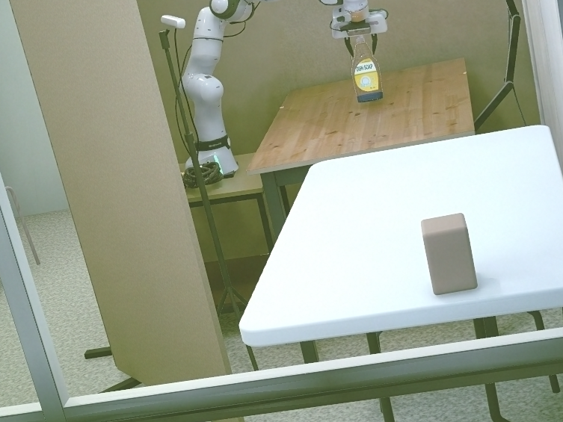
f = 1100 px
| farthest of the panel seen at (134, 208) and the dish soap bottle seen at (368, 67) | The dish soap bottle. |
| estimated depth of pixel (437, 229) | 2.2 m. |
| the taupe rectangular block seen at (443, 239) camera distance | 2.2 m. |
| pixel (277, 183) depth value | 3.6 m. |
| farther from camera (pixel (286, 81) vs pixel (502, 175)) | Pixel (286, 81). |
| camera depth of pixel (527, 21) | 4.4 m. |
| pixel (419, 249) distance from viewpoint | 2.5 m. |
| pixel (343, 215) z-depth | 2.8 m. |
